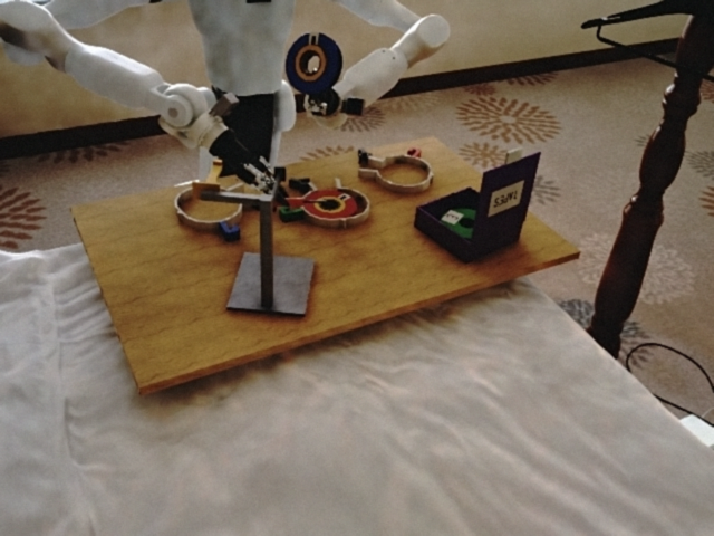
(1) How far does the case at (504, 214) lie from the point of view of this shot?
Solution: Roughly 1.49 m.
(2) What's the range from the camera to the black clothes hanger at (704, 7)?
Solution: Roughly 1.20 m.
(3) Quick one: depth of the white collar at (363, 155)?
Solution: Roughly 1.83 m.
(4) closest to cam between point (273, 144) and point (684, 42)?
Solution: Point (684, 42).
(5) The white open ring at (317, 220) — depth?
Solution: Roughly 1.57 m.
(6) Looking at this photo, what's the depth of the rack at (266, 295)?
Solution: Roughly 1.31 m.
